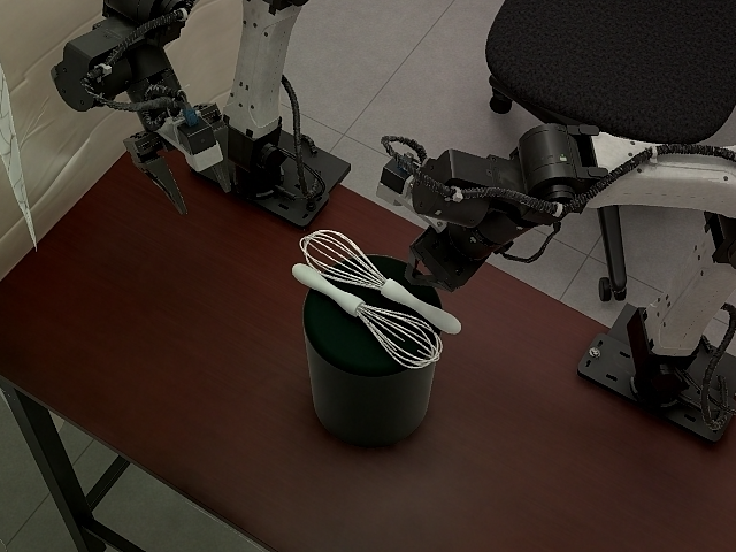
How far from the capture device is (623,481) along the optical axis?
162.2 cm

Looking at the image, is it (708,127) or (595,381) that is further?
(708,127)

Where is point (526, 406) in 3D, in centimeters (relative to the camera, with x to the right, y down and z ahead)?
(20.3, 16.8, 167.9)

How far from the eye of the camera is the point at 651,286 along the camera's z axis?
266.2 cm

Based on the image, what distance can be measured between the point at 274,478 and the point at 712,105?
1132mm

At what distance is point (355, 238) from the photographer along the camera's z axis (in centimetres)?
182.0

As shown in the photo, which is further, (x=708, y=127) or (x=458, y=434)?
(x=708, y=127)

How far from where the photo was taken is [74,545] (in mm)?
2349

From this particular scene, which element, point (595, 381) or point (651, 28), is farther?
point (651, 28)

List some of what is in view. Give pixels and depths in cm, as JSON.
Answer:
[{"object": "white whisk", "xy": [453, 327], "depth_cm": 147.9}]

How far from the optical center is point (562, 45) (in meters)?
2.358

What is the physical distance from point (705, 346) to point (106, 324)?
791 millimetres

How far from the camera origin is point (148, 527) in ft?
7.774

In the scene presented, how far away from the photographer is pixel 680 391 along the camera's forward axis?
1648 mm

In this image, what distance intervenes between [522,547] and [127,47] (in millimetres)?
745

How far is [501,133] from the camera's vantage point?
2.879 metres

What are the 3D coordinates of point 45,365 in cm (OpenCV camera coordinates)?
(-41.9, 11.6, 170.6)

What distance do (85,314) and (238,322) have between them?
0.670ft
